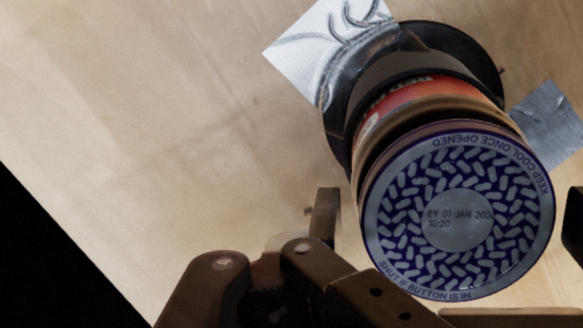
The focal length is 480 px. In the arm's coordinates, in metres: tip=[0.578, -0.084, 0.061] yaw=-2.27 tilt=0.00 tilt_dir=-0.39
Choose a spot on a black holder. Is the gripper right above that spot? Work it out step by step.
Black holder: pixel (446, 49)
Spot straight below the gripper: (412, 118)
Error right in the image ≈ 0.017 m
Error up in the image ≈ 0.039 m
Image right, in the arm's axes = (cos(yaw), sin(yaw)) = (cos(-2.27), sin(-2.27)) = (-0.644, -0.765)
Image up, in the arm's axes = (-sin(yaw), cos(yaw)) = (0.765, -0.644)
Move = error right · image right + error up · image up = 0.017 · (-0.644, -0.765) + 0.039 · (0.765, -0.644) = (0.019, -0.038) m
New position = tip + move = (0.578, -0.084) + (0.019, -0.038) = (0.597, -0.122) m
Distance to move = √(0.019² + (-0.038)²) = 0.042 m
Lined up (within 0.02 m)? 0.042 ≥ 0.02, so no
